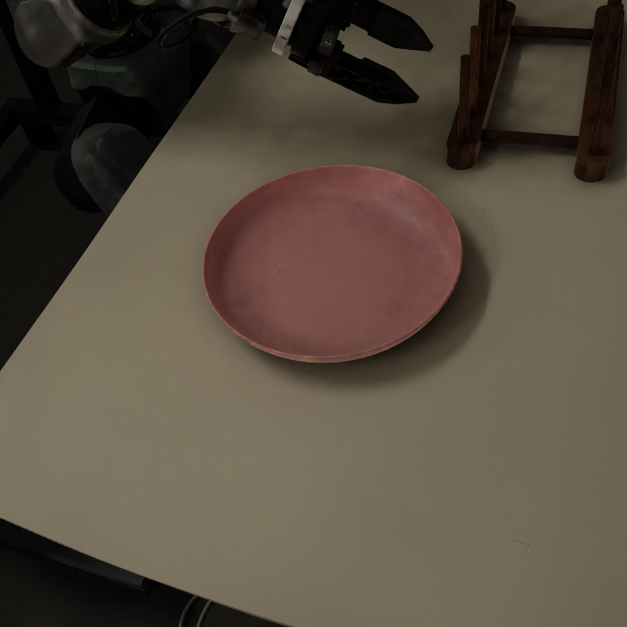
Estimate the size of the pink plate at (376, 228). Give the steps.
Physical span: about 19.2 cm
Edge pixels: (202, 263), (462, 263)
Span in the image = 462 - 202 = 260 px
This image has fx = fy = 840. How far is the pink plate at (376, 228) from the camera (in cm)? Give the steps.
Distance = focal length * physical span / span in the image = 840 * 19.2 / 260 = 62.0 cm
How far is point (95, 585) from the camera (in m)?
1.35
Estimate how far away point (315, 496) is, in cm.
53.1
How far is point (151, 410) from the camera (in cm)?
59.0
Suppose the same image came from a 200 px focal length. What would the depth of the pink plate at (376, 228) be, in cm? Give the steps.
Distance = focal length * physical span / span in the image = 200 * 19.2 / 260 = 14.8 cm
